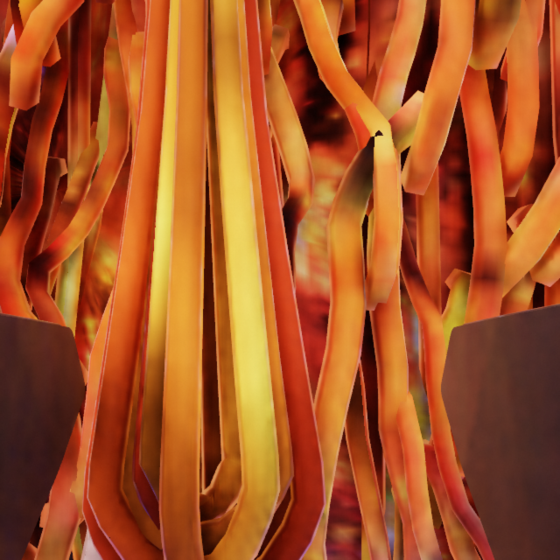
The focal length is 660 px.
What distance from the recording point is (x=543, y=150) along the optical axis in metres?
0.15

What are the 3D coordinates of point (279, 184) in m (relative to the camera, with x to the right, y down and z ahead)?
(0.000, -0.021, 0.143)

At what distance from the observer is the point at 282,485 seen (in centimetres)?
8.6

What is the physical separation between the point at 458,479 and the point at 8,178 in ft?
0.40

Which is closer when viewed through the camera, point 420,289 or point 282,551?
point 282,551

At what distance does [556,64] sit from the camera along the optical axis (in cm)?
14.2

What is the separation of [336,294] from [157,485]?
4.6cm

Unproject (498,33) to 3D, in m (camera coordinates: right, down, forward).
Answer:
(0.038, -0.043, 0.114)

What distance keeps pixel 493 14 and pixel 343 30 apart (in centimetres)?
3.4

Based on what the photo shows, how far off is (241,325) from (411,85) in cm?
8.3

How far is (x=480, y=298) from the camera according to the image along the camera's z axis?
4.92 inches

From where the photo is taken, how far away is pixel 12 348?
6.7cm

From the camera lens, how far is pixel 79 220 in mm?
141

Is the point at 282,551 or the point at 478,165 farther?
the point at 478,165

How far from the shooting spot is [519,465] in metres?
0.06

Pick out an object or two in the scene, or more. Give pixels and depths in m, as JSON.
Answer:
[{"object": "orange strands", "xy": [374, 180], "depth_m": 0.117}]

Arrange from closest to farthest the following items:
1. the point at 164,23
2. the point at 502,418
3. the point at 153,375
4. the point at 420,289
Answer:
the point at 502,418 → the point at 153,375 → the point at 164,23 → the point at 420,289

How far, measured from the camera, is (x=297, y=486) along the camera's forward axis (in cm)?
8.8
